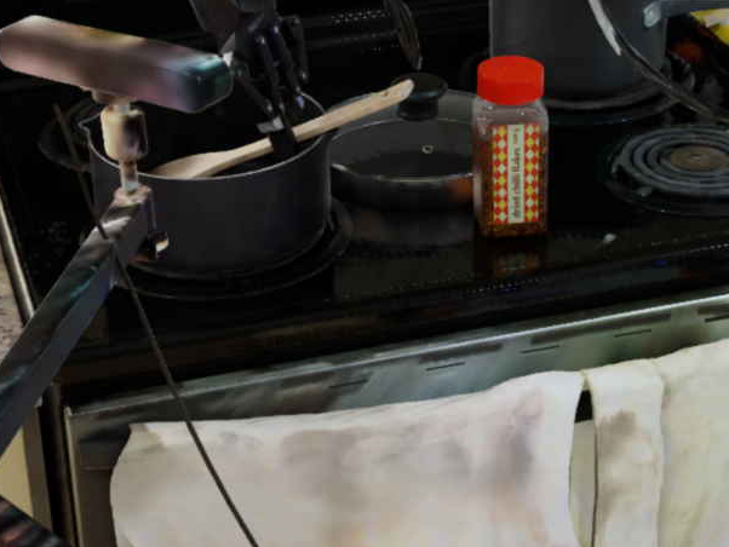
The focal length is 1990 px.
For the spot at (118, 117) versus the spot at (328, 386), the deeper object is the spot at (328, 386).
In this image, the depth of the spot at (468, 61) is roughly 7 ft.
The estimated distance from the spot at (303, 343) to the spot at (468, 61) is 2 ft.
